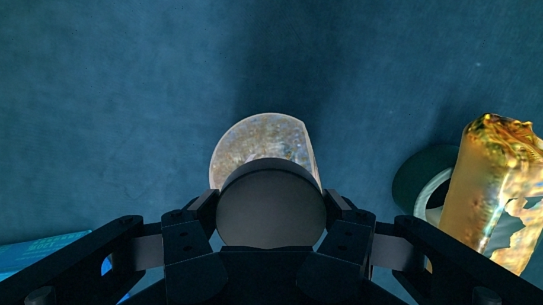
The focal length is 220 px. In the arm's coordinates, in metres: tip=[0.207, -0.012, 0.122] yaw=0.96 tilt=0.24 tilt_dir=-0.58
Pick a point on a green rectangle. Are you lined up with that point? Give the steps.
Green rectangle: pixel (500, 232)
Going straight down, the gripper lands at: (271, 172)
Error right in the picture: about 0.183 m
Error up in the picture: about -0.042 m
Picture right, in the arm's axes = (cos(yaw), sin(yaw)) = (cos(0.96), sin(0.96)) = (0.574, 0.819)
Picture up, in the arm's axes = (-sin(yaw), cos(yaw)) = (-0.819, 0.574)
Move = error right * picture right + error up * picture up = 0.183 * (0.574, 0.819) + (-0.042) * (-0.819, 0.574) = (0.139, 0.126) m
New position = tip + move = (0.207, -0.012) + (0.139, 0.126) = (0.346, 0.114) m
Distance to move = sqrt(0.139^2 + 0.126^2) = 0.188 m
Lined up (within 0.02 m)? 0.188 >= 0.02, so no
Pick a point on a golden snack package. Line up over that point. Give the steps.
Golden snack package: pixel (511, 163)
Going straight down, the gripper lands at: (271, 172)
Error right in the picture: about 0.175 m
Error up in the picture: about 0.017 m
Picture right, in the arm's axes = (cos(yaw), sin(yaw)) = (cos(0.96), sin(0.96)) = (0.574, 0.819)
Picture up, in the arm's axes = (-sin(yaw), cos(yaw)) = (-0.819, 0.574)
Move = error right * picture right + error up * picture up = 0.175 * (0.574, 0.819) + 0.017 * (-0.819, 0.574) = (0.087, 0.153) m
New position = tip + move = (0.207, -0.012) + (0.087, 0.153) = (0.294, 0.141) m
Distance to move = sqrt(0.087^2 + 0.153^2) = 0.176 m
Lined up already (within 0.02 m)? 0.176 >= 0.02, so no
